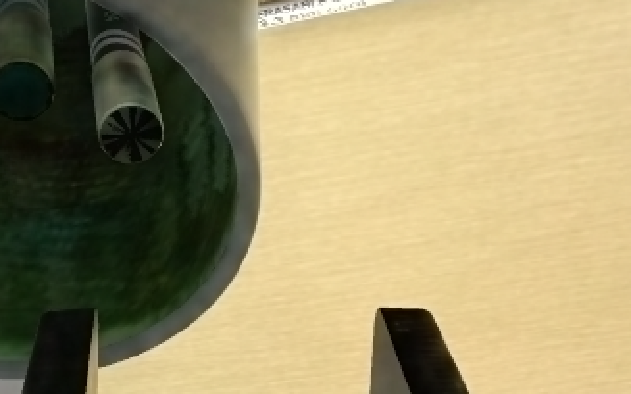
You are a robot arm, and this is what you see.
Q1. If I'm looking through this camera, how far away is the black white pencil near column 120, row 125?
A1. Roughly 0.150 metres.

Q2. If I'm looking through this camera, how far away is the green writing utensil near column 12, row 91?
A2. Roughly 0.146 metres.

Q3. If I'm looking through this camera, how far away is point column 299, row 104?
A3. Roughly 0.395 metres.

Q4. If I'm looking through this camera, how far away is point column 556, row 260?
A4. Roughly 0.440 metres.

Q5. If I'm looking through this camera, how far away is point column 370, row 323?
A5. Roughly 0.458 metres.

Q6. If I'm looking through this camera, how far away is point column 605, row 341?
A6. Roughly 0.466 metres.

